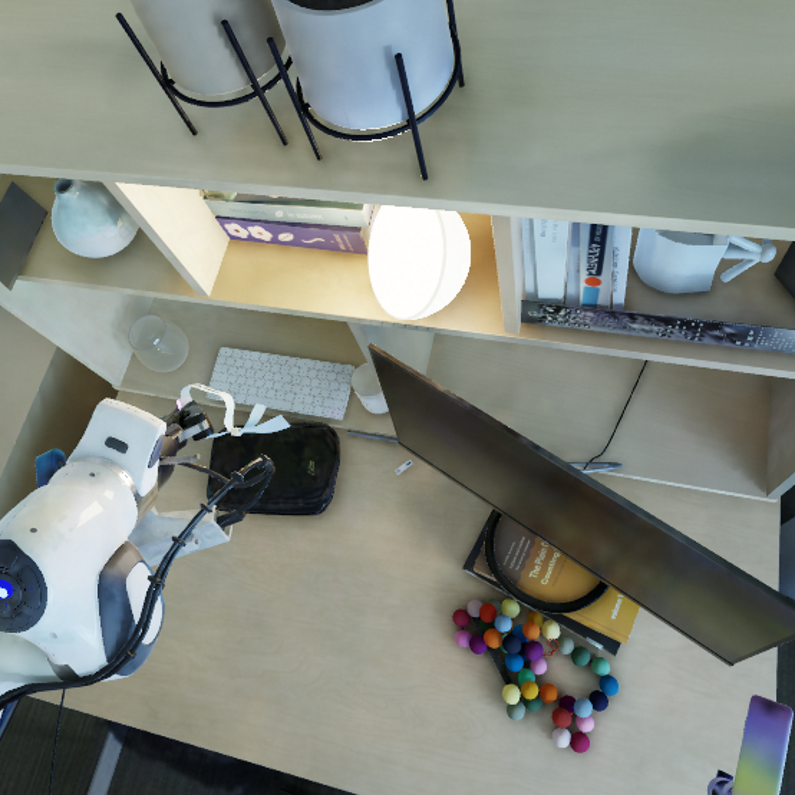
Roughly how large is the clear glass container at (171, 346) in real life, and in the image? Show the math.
Actual span ≈ 11.7 cm
Edge pixels: (136, 321), (180, 365)
Span in the image = √((180 - 136)² + (365 - 321)²) = 62 px
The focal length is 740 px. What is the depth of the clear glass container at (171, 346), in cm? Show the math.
Depth = focal length · actual span / span in the image = 740 · 11.7 / 62 = 139.6 cm
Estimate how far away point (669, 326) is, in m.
0.801
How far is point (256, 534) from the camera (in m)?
1.315
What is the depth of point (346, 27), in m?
0.496
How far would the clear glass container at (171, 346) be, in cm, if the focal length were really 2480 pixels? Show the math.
Depth = focal length · actual span / span in the image = 2480 · 11.7 / 62 = 468.0 cm
